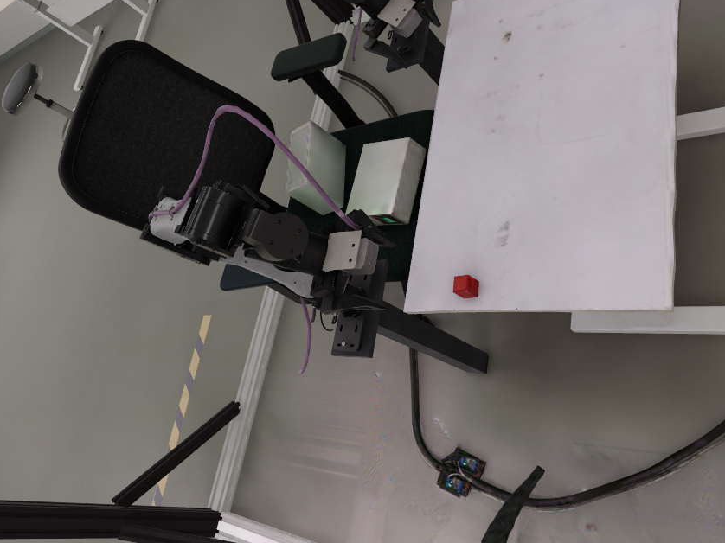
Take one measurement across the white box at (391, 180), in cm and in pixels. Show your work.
Actual size ≈ 16.0 cm
Opposite edges: (356, 172), (416, 187)
Size in the image = sqrt((416 - 356)^2 + (187 - 172)^2) = 62 px
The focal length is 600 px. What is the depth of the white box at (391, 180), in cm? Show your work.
Distance = focal length * actual size / size in the image = 600 * 16.0 / 62 = 154.8 cm
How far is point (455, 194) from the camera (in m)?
1.23
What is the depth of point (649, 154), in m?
1.02
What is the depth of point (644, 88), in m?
1.07
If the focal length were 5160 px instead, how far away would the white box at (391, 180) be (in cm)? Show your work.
Distance = focal length * actual size / size in the image = 5160 * 16.0 / 62 = 1331.6 cm
